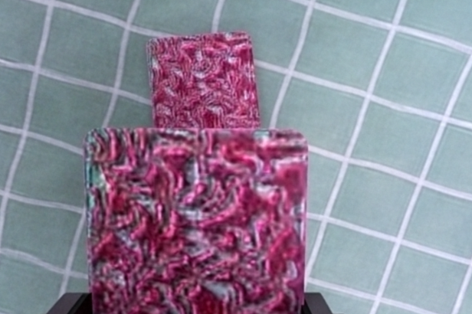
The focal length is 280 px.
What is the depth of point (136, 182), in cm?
7.2
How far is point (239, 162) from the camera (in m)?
0.07
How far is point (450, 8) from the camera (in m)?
0.15
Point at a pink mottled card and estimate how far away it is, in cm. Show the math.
Pixel: (168, 241)
Edge pixels: (87, 257), (304, 257)
Size in pixels = 304 − 87 = 217 px
Real size ≈ 5.7 cm
Depth = focal length × real size ÷ size in pixels = 280 × 5.7 ÷ 217 = 7.4 cm
